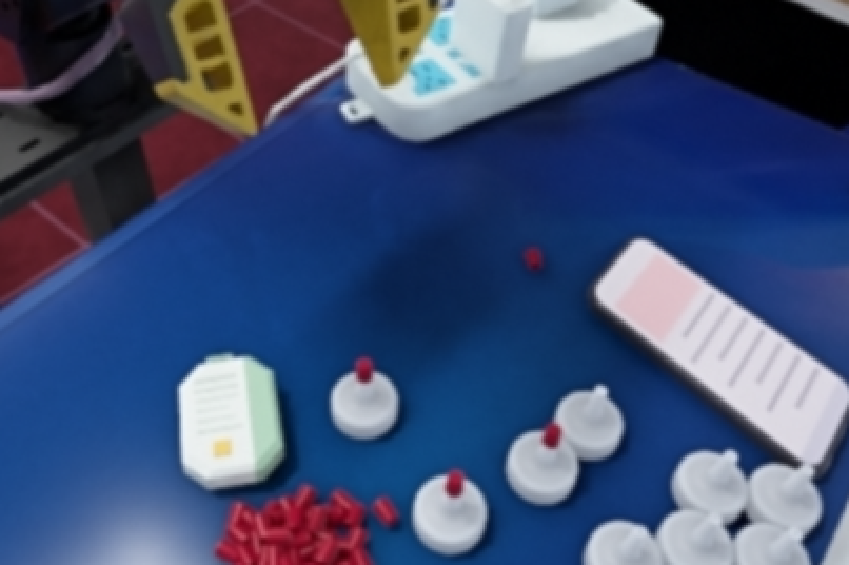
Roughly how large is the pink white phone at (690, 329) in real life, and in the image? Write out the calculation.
Physical size ≈ 14.4 cm
Edge pixels: (607, 267), (838, 441)
Size in pixels = √((838 - 607)² + (441 - 267)²) = 289 px
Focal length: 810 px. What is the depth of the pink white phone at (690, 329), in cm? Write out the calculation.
Depth = focal length · physical size / size in pixels = 810 · 14.4 / 289 = 40.4 cm
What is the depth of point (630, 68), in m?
0.616
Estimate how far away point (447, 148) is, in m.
0.543
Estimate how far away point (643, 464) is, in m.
0.390
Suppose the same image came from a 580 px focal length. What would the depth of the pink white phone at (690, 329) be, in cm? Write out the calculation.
Depth = focal length · physical size / size in pixels = 580 · 14.4 / 289 = 28.9 cm
